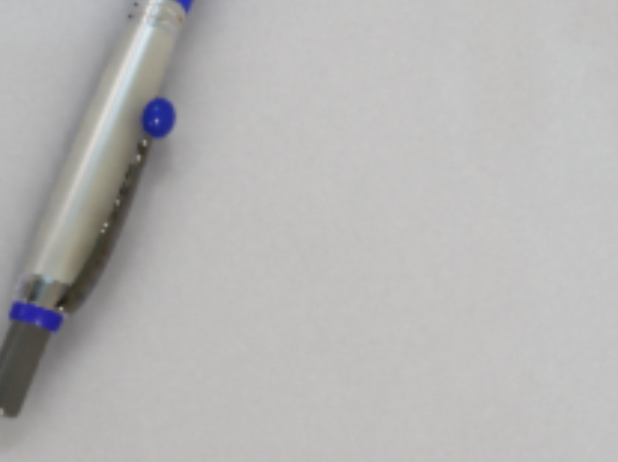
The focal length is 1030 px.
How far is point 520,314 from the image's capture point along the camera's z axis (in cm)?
18.7

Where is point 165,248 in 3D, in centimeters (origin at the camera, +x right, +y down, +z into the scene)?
(-2.4, 0.3, 17.8)

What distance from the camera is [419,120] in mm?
193

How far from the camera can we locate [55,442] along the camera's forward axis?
16.8 cm

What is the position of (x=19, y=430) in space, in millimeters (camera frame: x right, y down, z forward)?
(-44, 30, 167)

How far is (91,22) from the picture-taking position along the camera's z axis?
0.610 ft

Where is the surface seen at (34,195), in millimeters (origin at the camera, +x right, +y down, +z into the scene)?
(-45, -6, 177)

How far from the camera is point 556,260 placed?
7.50 inches

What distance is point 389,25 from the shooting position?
19.7cm

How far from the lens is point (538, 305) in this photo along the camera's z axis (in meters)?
0.19

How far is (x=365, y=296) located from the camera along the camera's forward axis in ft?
0.60

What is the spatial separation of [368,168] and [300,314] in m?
0.03

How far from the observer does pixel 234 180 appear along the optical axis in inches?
7.22
